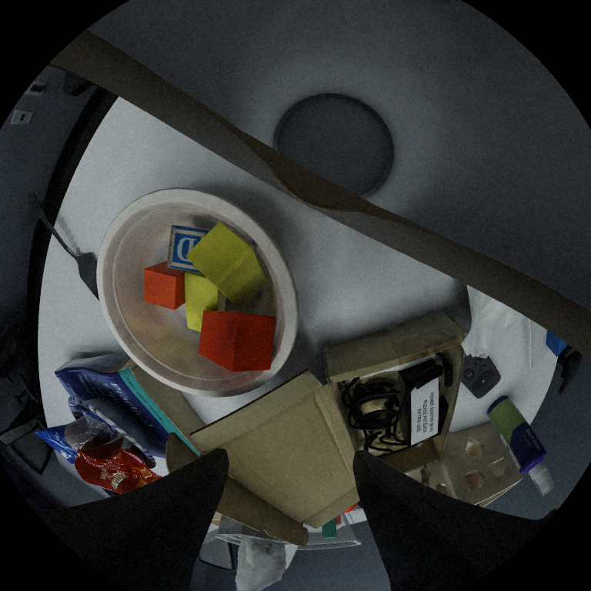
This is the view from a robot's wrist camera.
Determine whether the small red block located at [168, 295] is positioned at a distance of less than 200 mm from the camera. Write 1 for yes and 0 for no.
1
Camera-to-spray bottle located at [505, 419] range in millimeters?
Relative to the camera, the spray bottle located at [505, 419] sits at a depth of 222 mm.
What's the camera's distance to the yellow block located at [232, 258] in millimeters?
In this image, the depth of the yellow block located at [232, 258] is roughly 121 mm.
How far from the camera would you say the large red block located at [242, 330] is in millimeters?
The picture puts the large red block located at [242, 330] at a depth of 134 mm.
In this image, is the spot at [492, 378] over 500 mm away from the camera? Write 1 for yes and 0 for no.
0
